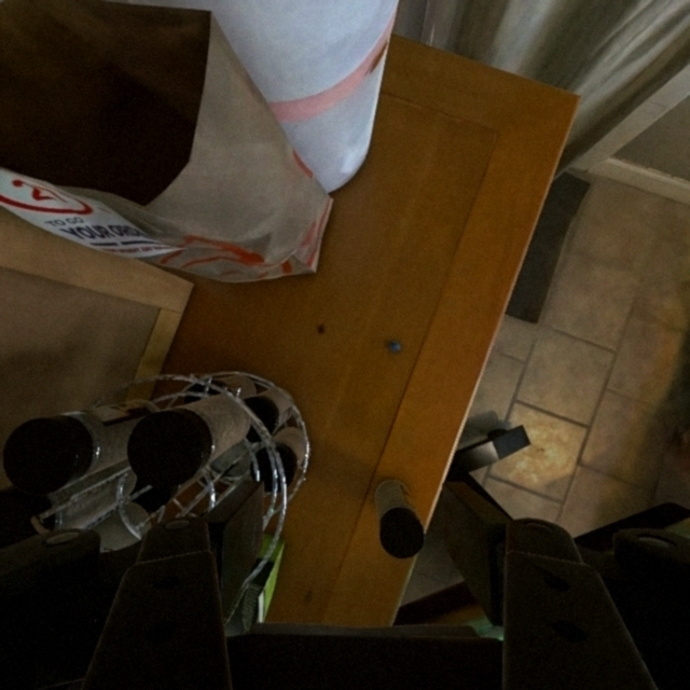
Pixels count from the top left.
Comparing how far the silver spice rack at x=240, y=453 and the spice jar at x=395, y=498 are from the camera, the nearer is the spice jar.
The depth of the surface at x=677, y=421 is 1.255 metres.
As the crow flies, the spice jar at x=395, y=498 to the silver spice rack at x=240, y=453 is 0.194 metres.
